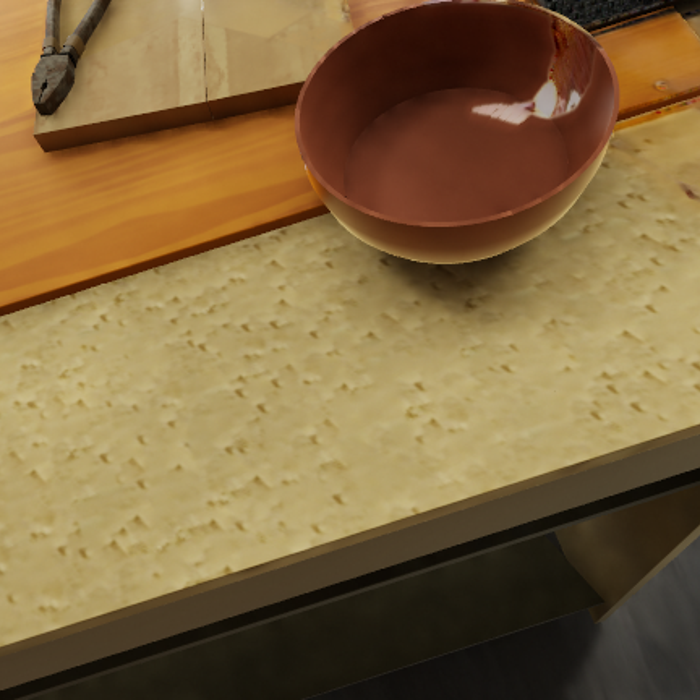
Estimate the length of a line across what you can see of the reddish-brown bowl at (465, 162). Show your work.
Physical size ≈ 19.2 cm
Edges: (294, 132), (612, 132)
Size in the image = 612 − 294 = 318 px
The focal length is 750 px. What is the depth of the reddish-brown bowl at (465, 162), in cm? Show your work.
Distance from the camera = focal length × physical size ÷ size in the image = 750 × 19.2 ÷ 318 = 45.3 cm
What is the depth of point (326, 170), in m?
0.493
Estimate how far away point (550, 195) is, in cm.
40.6
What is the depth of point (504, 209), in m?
0.476
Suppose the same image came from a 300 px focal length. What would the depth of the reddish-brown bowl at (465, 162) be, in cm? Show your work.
Distance from the camera = focal length × physical size ÷ size in the image = 300 × 19.2 ÷ 318 = 18.1 cm
